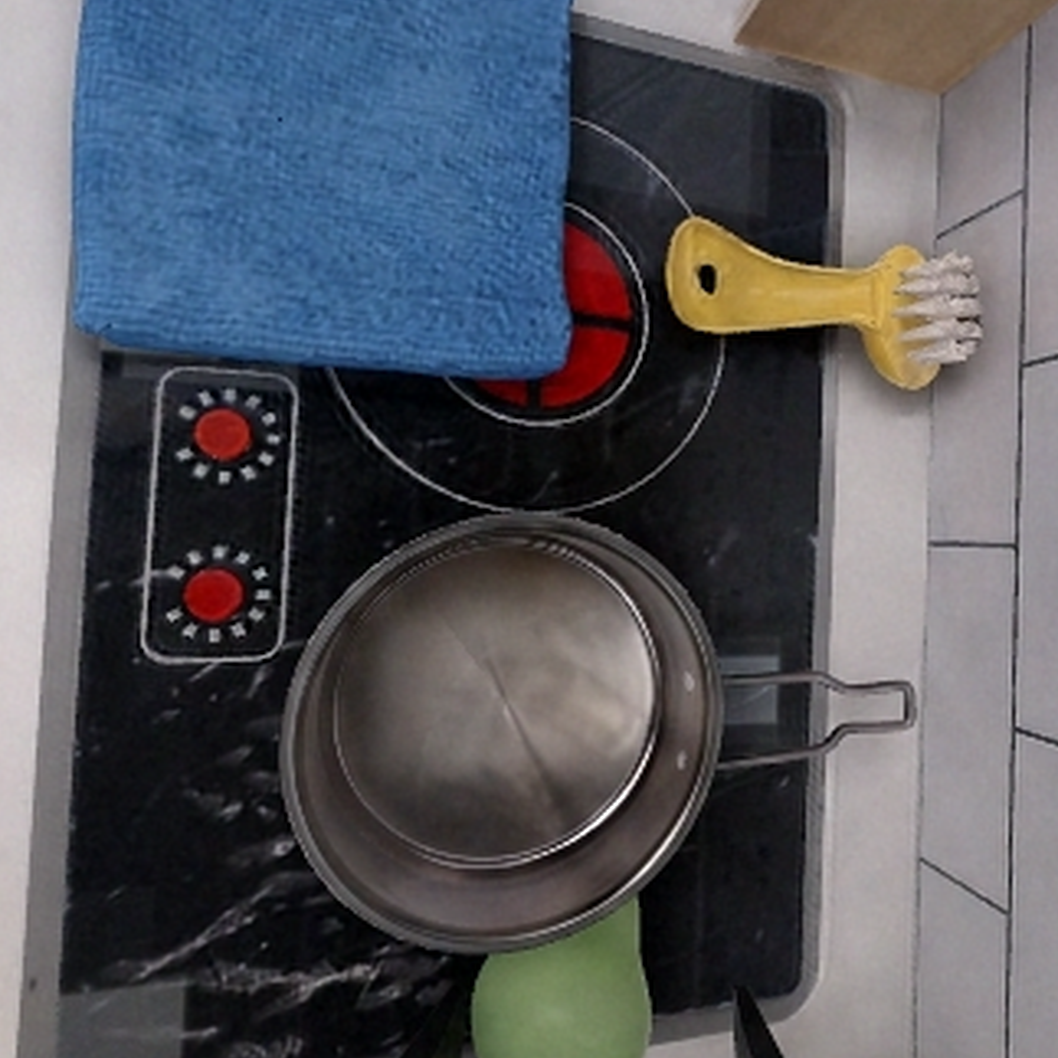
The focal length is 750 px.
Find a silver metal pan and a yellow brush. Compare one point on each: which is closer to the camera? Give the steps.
Silver metal pan: pixel (538, 794), depth ≈ 19.3 cm
Yellow brush: pixel (781, 296), depth ≈ 21.4 cm
Comparison: 19.3 < 21.4
Closer to the camera: silver metal pan
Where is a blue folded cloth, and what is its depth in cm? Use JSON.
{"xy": [299, 76], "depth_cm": 17.3}
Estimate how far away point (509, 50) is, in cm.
18.8
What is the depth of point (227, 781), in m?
0.172
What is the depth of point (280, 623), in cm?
17.6
